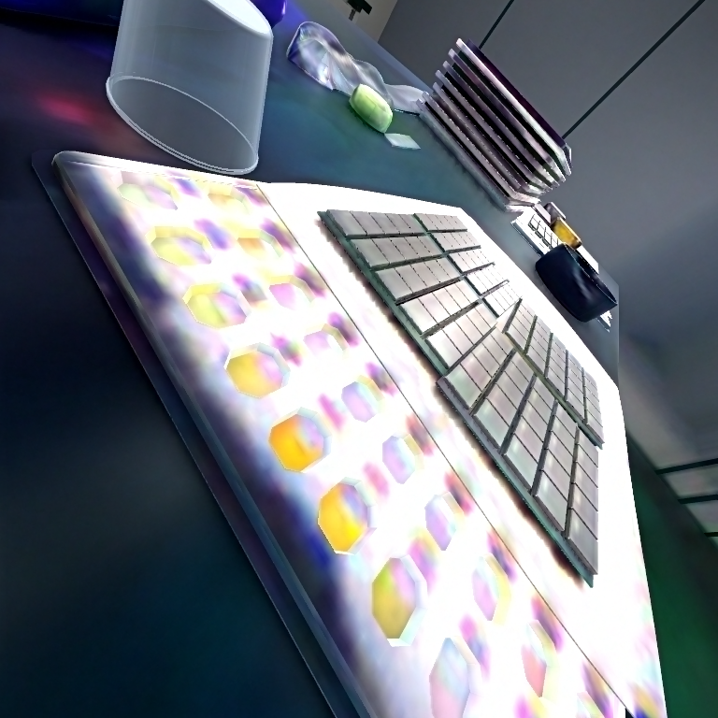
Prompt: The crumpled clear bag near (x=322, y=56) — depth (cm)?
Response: The depth is 34.4 centimetres.

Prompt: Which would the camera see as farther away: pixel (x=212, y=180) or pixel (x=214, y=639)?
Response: Probably pixel (x=212, y=180).

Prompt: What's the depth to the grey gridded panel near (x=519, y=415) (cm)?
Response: 18.1 centimetres, roughly.

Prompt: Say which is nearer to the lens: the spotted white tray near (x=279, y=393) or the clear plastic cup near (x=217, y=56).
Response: Should be the spotted white tray.

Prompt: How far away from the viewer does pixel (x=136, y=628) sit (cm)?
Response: Around 6.4 centimetres.

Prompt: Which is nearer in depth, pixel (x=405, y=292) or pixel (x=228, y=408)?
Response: Pixel (x=228, y=408), by the look of it.

